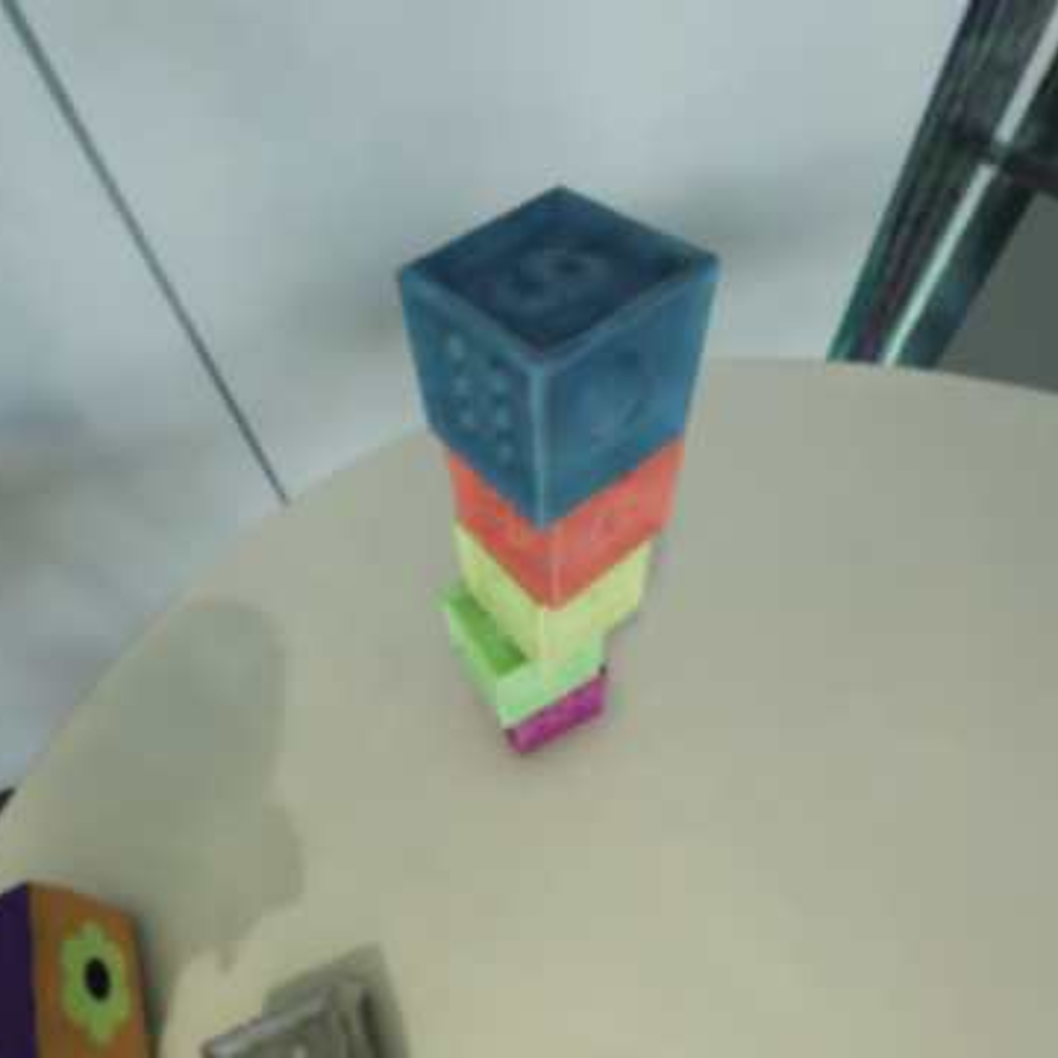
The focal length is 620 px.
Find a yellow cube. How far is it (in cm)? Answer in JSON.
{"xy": [580, 627], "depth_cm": 25.3}
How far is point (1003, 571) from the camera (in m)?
0.37
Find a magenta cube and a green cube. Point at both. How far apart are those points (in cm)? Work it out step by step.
Magenta cube: pixel (551, 724), depth ≈ 33.7 cm
Green cube: pixel (509, 686), depth ≈ 27.3 cm
Difference in the image plane ≈ 4.6 cm
Depth difference = 33.7 - 27.3 = 6.4 cm
Total distance = sqrt(difference in the image plane^2 + depth difference^2) = sqrt(4.6^2 + 6.4^2) = 7.9 cm
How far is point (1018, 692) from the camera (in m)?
0.33
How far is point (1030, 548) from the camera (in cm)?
37.2
